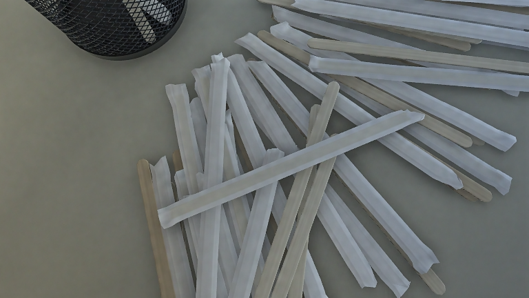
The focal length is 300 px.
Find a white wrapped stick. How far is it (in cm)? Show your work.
Pixel: (187, 210)
Opposite edges: (159, 220), (414, 111)
Span in pixels = sqrt((414 - 159)^2 + (220 - 111)^2) = 277 px
Physical span ≈ 14.7 cm
Depth = focal length * physical span / span in pixels = 300 * 14.7 / 277 = 15.9 cm
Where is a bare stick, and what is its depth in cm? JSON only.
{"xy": [288, 223], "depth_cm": 15.6}
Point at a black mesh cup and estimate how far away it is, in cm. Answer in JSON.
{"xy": [103, 30], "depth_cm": 19.7}
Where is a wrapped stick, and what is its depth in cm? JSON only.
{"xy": [448, 28], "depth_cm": 18.1}
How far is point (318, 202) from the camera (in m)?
0.158
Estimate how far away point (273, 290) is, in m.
0.149
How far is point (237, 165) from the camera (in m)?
0.170
